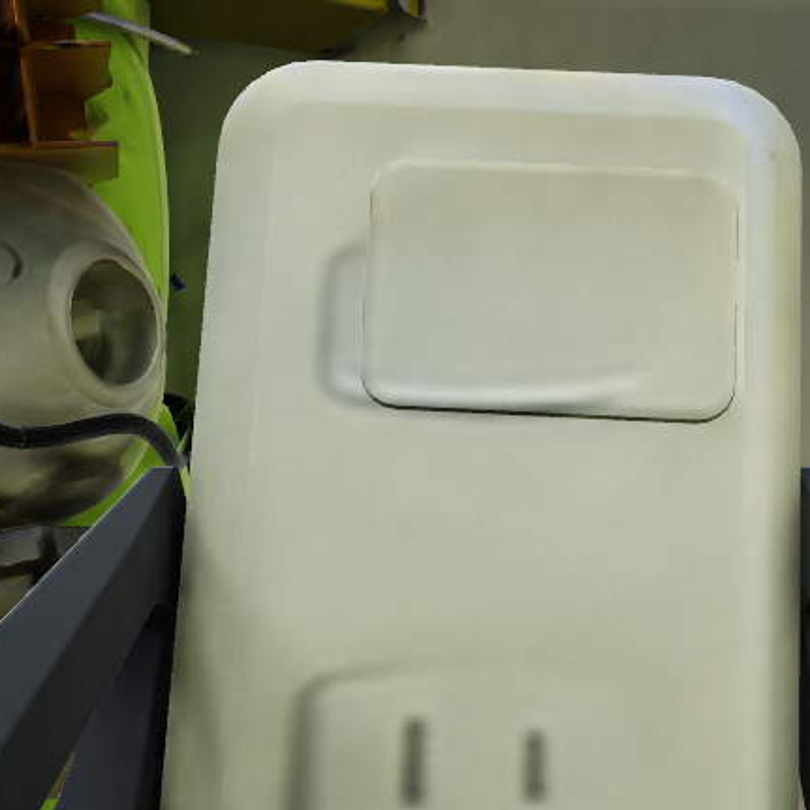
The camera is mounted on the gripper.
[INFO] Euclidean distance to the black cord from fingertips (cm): 20
